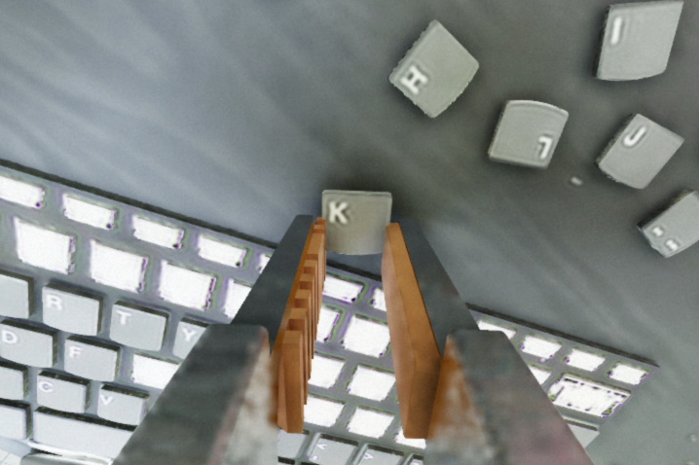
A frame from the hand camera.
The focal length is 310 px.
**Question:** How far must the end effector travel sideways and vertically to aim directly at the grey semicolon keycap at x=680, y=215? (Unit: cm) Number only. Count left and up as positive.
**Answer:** -8.8, +0.4

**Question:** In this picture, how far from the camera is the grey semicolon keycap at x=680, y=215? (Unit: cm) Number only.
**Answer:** 8.2

